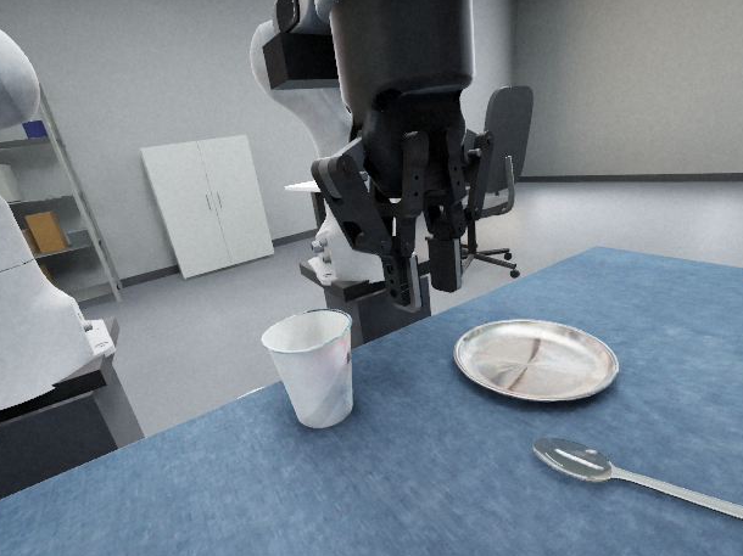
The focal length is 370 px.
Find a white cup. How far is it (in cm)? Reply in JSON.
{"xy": [297, 358], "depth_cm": 28.5}
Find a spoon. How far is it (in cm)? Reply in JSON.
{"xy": [570, 455], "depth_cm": 25.3}
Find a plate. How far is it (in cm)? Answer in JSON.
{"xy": [535, 352], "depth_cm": 37.4}
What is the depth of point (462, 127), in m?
0.229
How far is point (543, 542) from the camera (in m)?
0.207
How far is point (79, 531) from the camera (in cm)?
26.0
